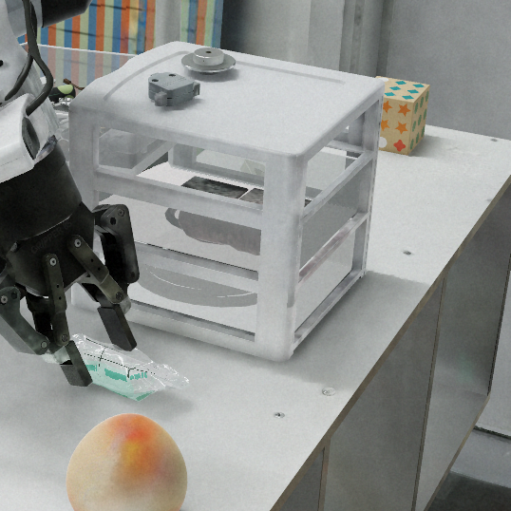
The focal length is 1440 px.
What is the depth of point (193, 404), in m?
1.059
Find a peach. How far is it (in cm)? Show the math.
Pixel: (128, 480)
Edges: (66, 491), (184, 461)
Span in pixels = √((184 − 66)² + (491 − 461)²) = 122 px
Actual span ≈ 7.6 cm
Distance = focal length × actual span ÷ span in pixels = 1440 × 7.6 ÷ 122 = 89.7 cm
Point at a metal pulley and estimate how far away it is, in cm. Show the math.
Pixel: (200, 64)
Edges: (181, 61), (235, 61)
Span in pixels = 235 − 181 = 54 px
Actual span ≈ 4.3 cm
Distance = focal length × actual span ÷ span in pixels = 1440 × 4.3 ÷ 54 = 114.7 cm
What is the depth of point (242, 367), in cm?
110.6
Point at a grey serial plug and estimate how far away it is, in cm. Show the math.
Pixel: (174, 91)
Edges: (148, 89), (200, 89)
Span in pixels = 200 − 148 = 52 px
Actual span ≈ 4.1 cm
Distance = focal length × actual span ÷ span in pixels = 1440 × 4.1 ÷ 52 = 113.5 cm
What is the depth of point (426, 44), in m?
2.194
